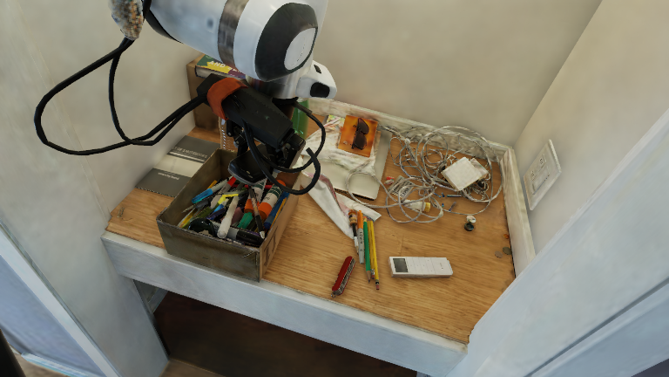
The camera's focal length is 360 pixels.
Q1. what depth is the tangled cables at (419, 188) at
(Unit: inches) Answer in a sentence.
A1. The tangled cables at (419, 188) lie at roughly 33.7 inches from the camera.

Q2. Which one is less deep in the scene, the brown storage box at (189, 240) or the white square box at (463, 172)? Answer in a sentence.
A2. Depth-wise, of the brown storage box at (189, 240) and the white square box at (463, 172), the nearer is the brown storage box.

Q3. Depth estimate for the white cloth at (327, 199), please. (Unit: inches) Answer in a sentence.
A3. The white cloth at (327, 199) sits 32.7 inches from the camera.

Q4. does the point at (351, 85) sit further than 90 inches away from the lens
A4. nope

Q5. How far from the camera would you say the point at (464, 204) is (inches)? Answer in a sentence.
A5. In camera coordinates, the point at (464, 204) has a depth of 36.5 inches.

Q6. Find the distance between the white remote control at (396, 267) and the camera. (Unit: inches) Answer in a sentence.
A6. The white remote control at (396, 267) lies at roughly 29.0 inches from the camera.

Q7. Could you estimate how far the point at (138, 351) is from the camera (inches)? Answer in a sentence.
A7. The photo places the point at (138, 351) at a depth of 40.0 inches.

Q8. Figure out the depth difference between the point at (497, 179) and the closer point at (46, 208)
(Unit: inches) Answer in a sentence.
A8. From the viewpoint, the point at (497, 179) is farther than the point at (46, 208) by approximately 17.5 inches.

